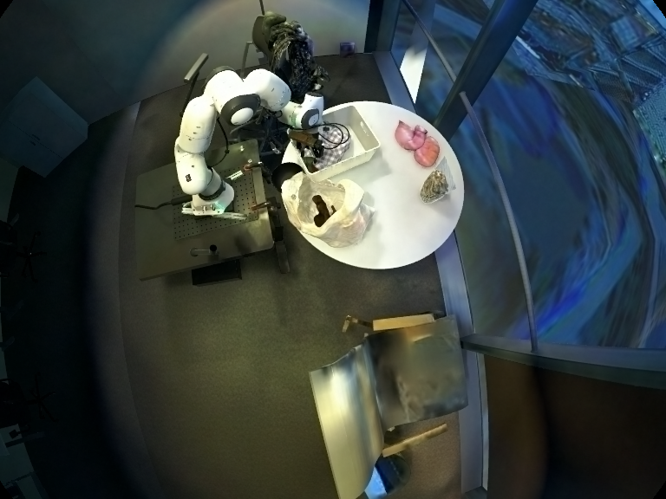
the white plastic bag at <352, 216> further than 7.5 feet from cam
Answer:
no
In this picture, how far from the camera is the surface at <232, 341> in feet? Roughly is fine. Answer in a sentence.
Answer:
In camera coordinates, the surface at <232, 341> has a depth of 6 feet.
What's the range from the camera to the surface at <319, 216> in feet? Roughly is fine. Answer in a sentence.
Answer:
The picture puts the surface at <319, 216> at a depth of 4 feet.
